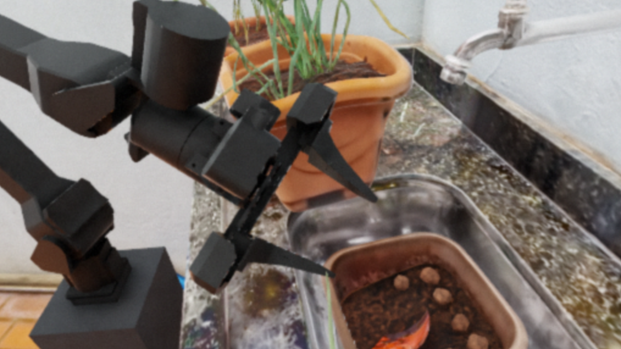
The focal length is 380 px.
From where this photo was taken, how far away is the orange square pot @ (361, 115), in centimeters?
51.3 centimetres.
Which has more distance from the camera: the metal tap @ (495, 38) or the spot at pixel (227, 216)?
The spot at pixel (227, 216).
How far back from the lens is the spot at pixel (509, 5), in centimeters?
32.4 centimetres.
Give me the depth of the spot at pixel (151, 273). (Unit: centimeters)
54.7 centimetres.
